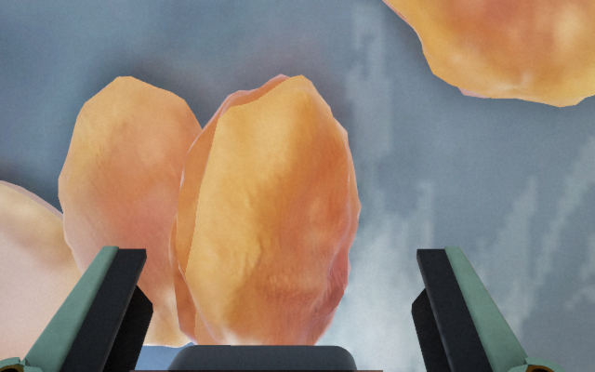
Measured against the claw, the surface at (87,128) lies left.
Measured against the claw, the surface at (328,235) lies right.
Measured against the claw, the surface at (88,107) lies left.
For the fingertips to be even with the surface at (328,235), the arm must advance 1.2 centimeters.
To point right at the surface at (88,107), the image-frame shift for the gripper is up.
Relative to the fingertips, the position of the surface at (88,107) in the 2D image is higher.
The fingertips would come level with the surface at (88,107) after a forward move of 2.2 centimeters.
